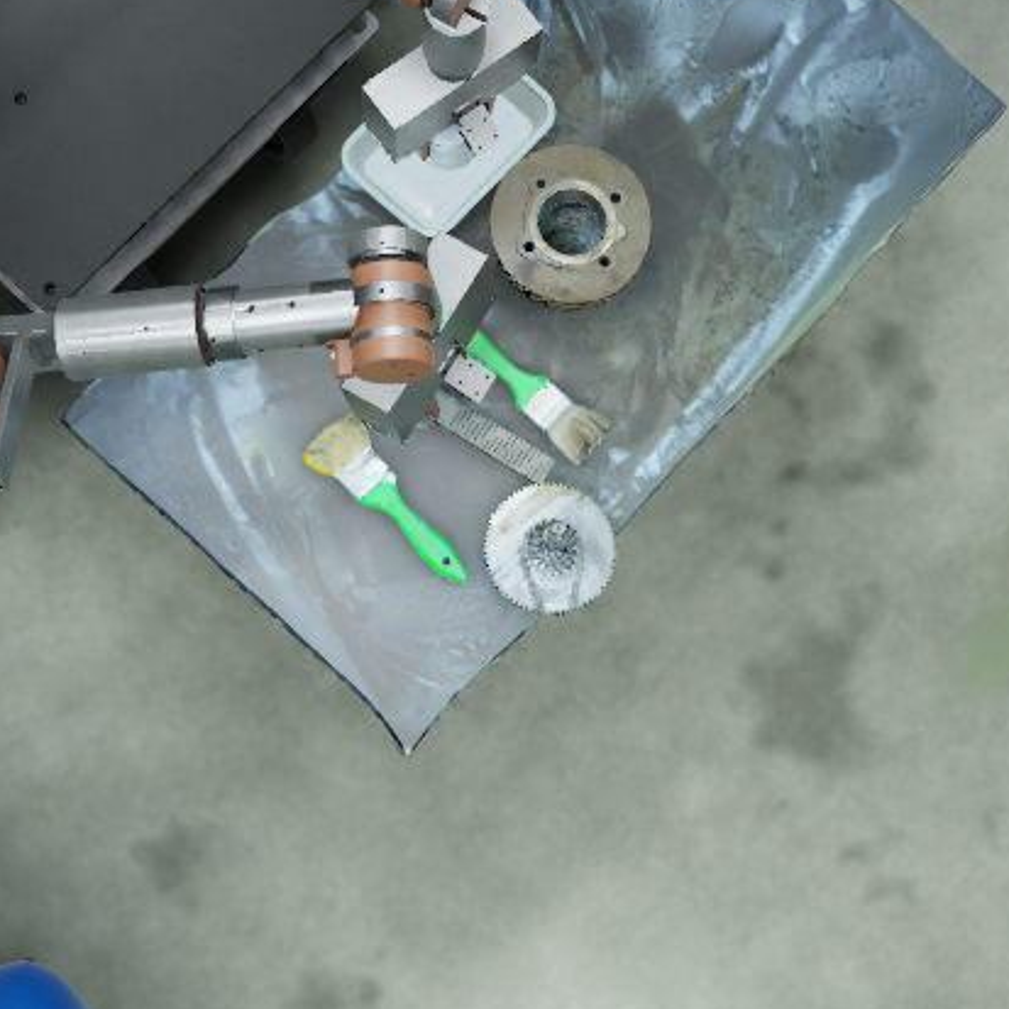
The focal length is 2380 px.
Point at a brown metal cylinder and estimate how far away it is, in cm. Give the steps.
Position in the image: (619, 240)
Edges: (570, 144), (570, 312)
Size in pixels = 312 − 144 = 168 px
Physical size ≈ 13.8 cm
Distance = focal length × physical size / size in pixels = 2380 × 13.8 / 168 = 195.5 cm
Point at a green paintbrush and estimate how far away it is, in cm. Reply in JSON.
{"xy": [563, 431], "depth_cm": 199.7}
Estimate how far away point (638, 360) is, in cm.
202.6
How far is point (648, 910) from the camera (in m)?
2.64
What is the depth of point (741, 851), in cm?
265.9
